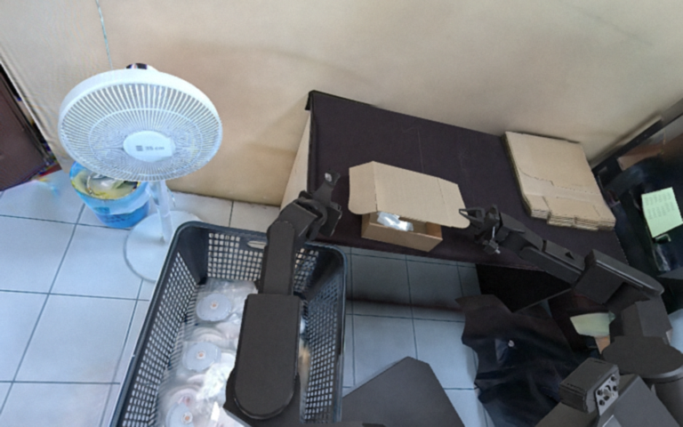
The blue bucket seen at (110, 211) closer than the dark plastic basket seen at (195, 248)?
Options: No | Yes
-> No
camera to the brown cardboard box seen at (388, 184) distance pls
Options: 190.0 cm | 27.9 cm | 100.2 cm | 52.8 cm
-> 100.2 cm
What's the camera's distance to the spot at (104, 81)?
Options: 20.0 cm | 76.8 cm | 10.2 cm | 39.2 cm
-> 76.8 cm
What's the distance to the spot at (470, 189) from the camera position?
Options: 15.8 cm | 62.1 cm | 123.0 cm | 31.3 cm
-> 123.0 cm
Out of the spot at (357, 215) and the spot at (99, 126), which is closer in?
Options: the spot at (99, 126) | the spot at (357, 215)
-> the spot at (99, 126)
